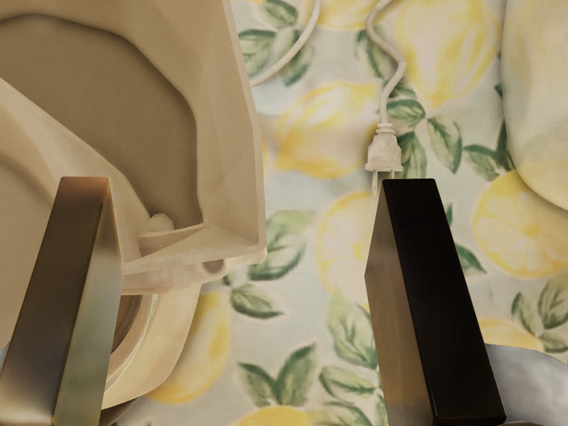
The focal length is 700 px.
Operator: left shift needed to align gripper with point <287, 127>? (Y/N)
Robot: N.
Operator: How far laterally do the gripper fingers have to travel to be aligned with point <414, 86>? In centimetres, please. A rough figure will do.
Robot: 12 cm right.
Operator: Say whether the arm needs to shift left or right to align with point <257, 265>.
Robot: Right.
